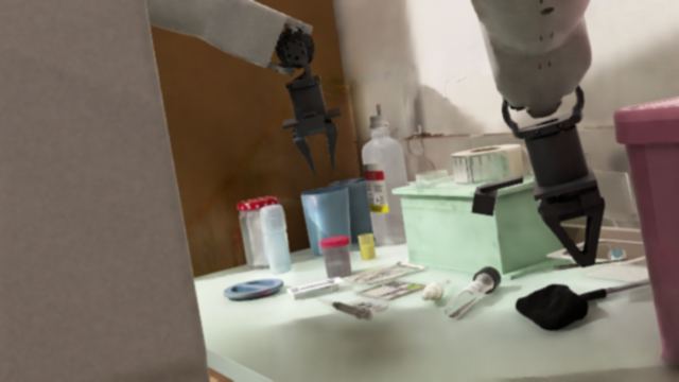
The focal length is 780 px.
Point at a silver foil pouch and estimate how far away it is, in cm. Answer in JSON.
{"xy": [362, 277], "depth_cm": 117.2}
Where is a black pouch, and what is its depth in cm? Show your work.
Location: (566, 309)
Endpoints: (528, 319), (579, 295)
Span in pixels = sqrt((579 - 528)^2 + (319 - 295)^2) = 56 px
Physical span ≈ 6.0 cm
Distance from the camera = focal length * physical span / span in pixels = 780 * 6.0 / 56 = 83.6 cm
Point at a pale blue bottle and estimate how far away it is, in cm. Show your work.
Location: (275, 257)
Endpoints: (275, 232), (282, 273)
Span in pixels = sqrt((282 - 275)^2 + (273 - 232)^2) = 42 px
Physical span ≈ 7.1 cm
Distance from the camera = focal length * physical span / span in pixels = 780 * 7.1 / 42 = 131.9 cm
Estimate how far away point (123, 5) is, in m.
0.541
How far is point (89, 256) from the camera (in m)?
0.542
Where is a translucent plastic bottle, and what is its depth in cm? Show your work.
Location: (387, 153)
Endpoints: (377, 115), (395, 244)
Span in pixels = sqrt((395 - 377)^2 + (244 - 115)^2) = 130 px
Physical span ≈ 23.5 cm
Distance from the camera = focal length * physical span / span in pixels = 780 * 23.5 / 130 = 141.0 cm
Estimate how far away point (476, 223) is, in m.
1.082
